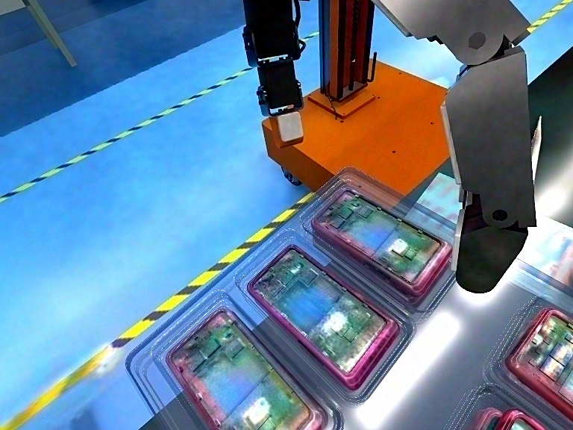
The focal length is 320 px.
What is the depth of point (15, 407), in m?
0.941
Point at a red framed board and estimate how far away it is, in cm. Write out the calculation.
Pixel: (359, 217)
Opposite edges: (329, 201), (437, 274)
Apparent span = √((437 − 329)² + (274 − 201)²) = 130 px
Actual span ≈ 12.3 cm
Depth = focal length × actual span / apparent span = 320 × 12.3 / 130 = 30.3 cm
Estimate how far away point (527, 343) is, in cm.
23.3
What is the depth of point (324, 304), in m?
0.270
